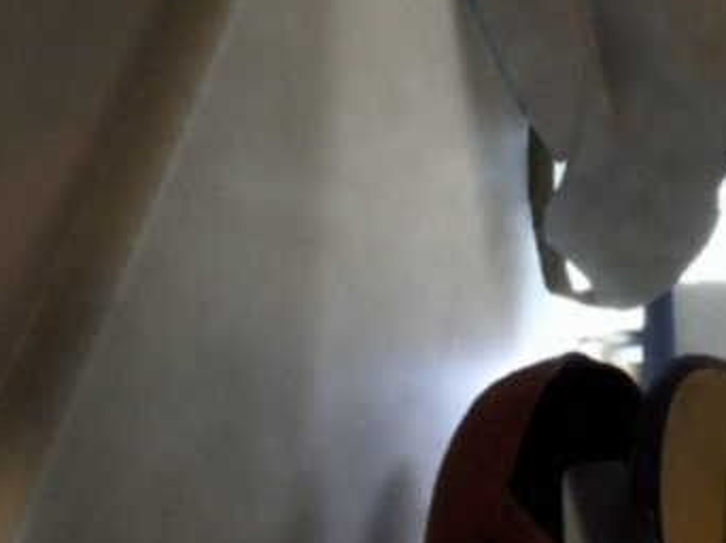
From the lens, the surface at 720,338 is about seventy-nine centimetres away.
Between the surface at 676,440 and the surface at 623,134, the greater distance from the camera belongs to the surface at 623,134.
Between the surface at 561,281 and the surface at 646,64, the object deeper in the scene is the surface at 561,281.
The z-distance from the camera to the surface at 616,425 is thirty-two centimetres.
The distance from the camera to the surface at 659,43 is fifty centimetres.
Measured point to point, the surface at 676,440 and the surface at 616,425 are twelve centimetres apart.
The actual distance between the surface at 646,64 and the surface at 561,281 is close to sixteen centimetres.
